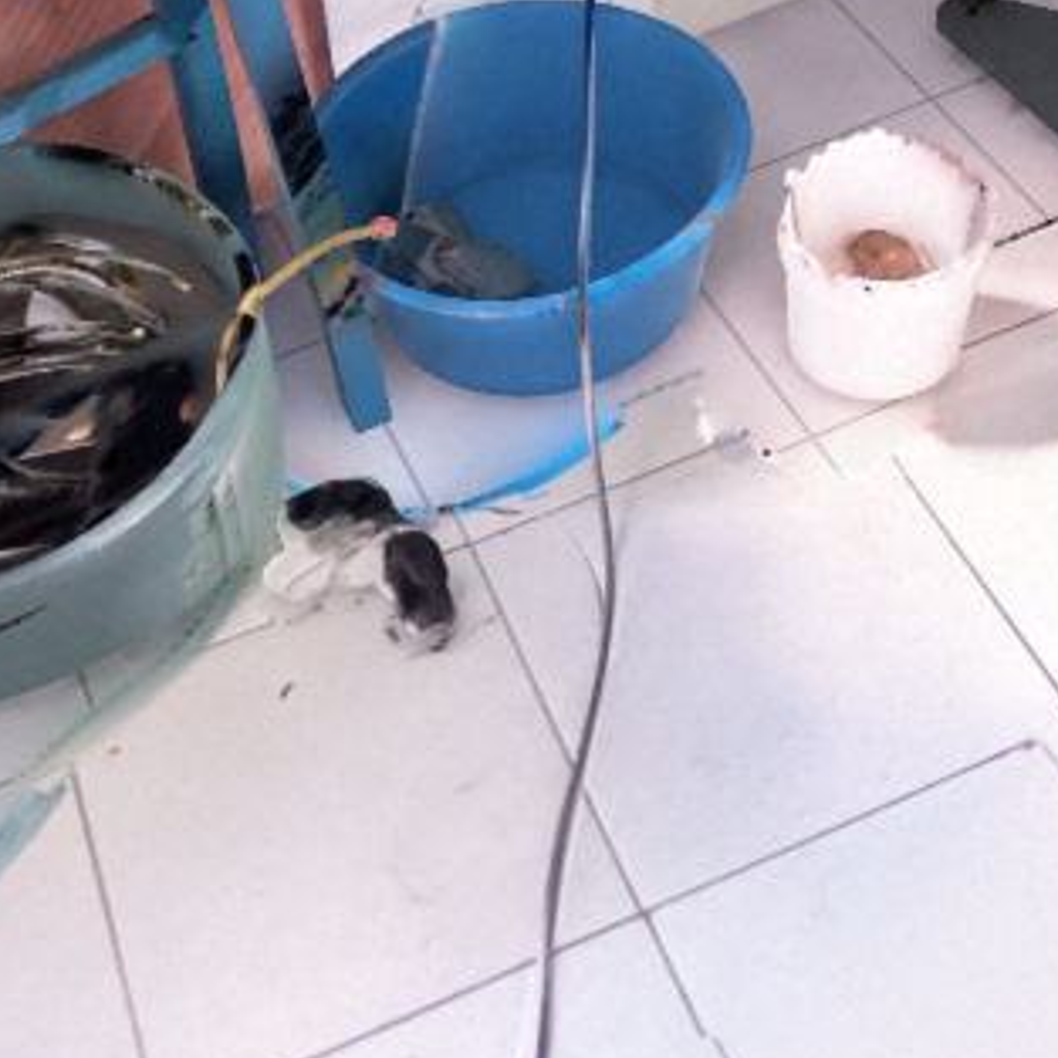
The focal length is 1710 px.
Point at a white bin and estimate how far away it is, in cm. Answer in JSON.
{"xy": [846, 356], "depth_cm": 199.9}
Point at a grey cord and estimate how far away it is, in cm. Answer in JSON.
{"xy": [583, 312], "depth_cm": 189.9}
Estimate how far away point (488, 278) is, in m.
2.177
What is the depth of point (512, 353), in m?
2.021
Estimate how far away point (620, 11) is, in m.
2.201
